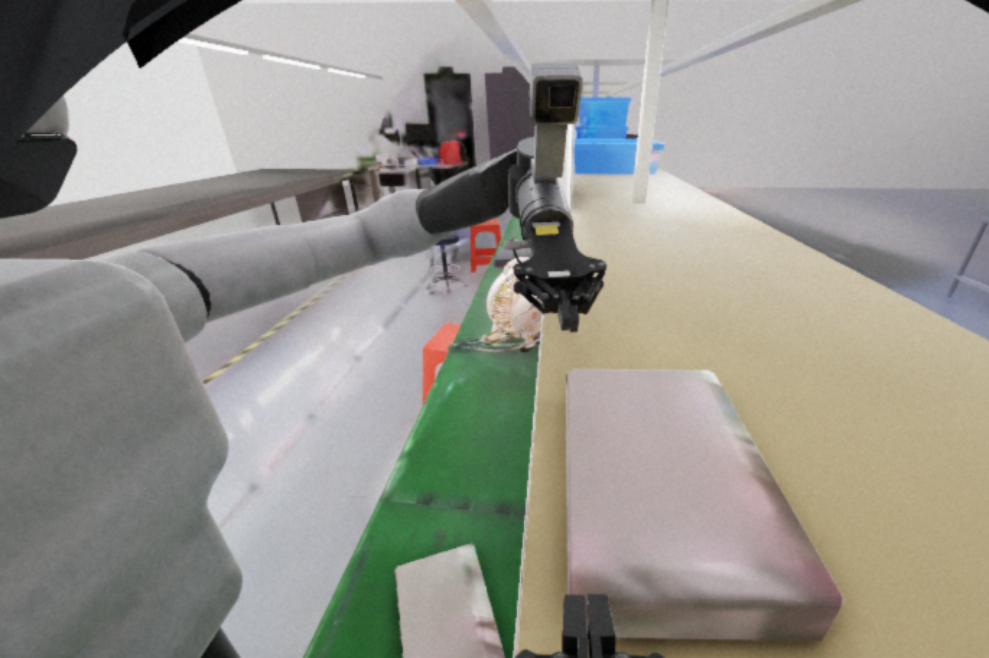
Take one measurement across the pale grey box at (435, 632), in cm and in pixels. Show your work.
Real span ≈ 11.9 cm
Endpoints: (401, 642), (493, 617)
Apparent span = √((493 - 401)² + (642 - 617)²) = 95 px
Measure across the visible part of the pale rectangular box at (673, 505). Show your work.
Real span ≈ 12.1 cm
Endpoints: (567, 505), (791, 505)
Apparent span = 791 - 567 = 224 px
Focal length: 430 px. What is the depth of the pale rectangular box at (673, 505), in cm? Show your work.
Distance from the camera = focal length × real span / apparent span = 430 × 12.1 / 224 = 23.2 cm
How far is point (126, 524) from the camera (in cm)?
32.0
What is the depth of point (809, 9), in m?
1.116
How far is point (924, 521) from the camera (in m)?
0.257
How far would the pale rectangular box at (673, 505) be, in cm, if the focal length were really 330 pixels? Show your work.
Distance from the camera = focal length × real span / apparent span = 330 × 12.1 / 224 = 17.8 cm
